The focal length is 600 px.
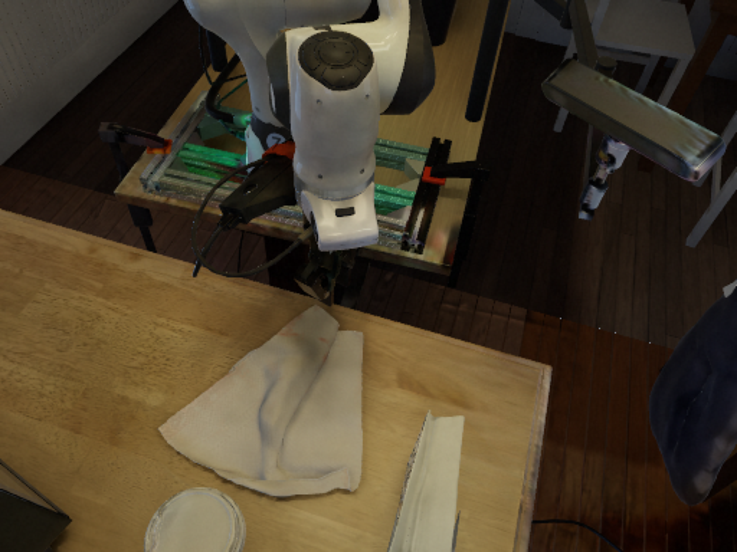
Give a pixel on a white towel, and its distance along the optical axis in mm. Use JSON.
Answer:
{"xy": [313, 383], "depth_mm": 814}

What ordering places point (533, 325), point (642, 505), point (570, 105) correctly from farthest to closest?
point (533, 325) > point (642, 505) > point (570, 105)

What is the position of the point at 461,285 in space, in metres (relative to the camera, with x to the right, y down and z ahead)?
(0.322, 0.032, 2.092)

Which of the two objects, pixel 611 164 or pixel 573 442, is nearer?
pixel 611 164

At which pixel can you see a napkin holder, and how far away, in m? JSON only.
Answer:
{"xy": [431, 523], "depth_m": 0.540}

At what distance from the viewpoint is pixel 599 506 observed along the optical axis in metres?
1.634

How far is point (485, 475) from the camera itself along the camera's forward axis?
749mm

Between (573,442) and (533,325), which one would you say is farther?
(533,325)

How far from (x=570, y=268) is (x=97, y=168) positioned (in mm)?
1850

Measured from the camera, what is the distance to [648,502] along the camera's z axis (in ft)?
5.407

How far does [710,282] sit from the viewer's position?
7.064ft

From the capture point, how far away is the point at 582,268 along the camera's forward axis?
216.8cm

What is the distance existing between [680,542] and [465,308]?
890mm

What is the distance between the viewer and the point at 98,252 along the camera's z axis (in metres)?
0.940

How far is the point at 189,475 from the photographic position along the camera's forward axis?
0.731 m

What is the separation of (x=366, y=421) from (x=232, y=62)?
34.49 inches

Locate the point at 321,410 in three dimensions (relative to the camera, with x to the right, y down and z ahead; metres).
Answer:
(-0.061, 0.176, 0.789)

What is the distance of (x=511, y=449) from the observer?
0.772m

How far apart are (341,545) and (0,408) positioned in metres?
0.469
